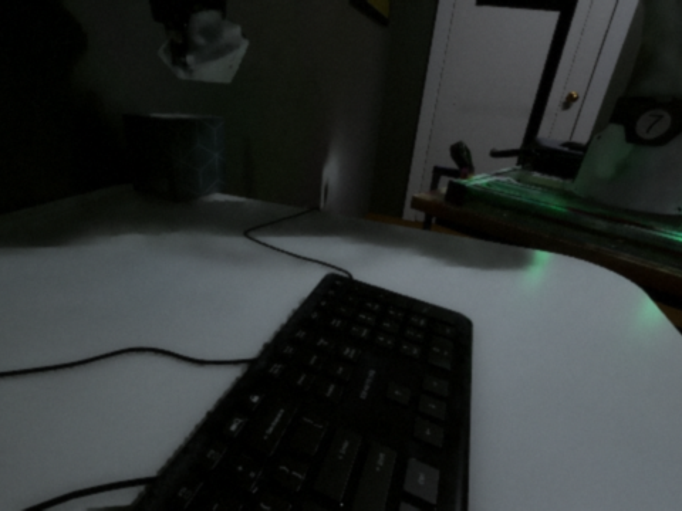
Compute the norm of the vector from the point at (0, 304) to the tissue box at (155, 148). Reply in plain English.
The distance is about 337 mm.
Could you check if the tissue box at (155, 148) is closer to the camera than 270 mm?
No
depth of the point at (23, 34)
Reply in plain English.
Its depth is about 465 mm.
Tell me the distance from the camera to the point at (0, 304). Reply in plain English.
I'd say 298 mm.
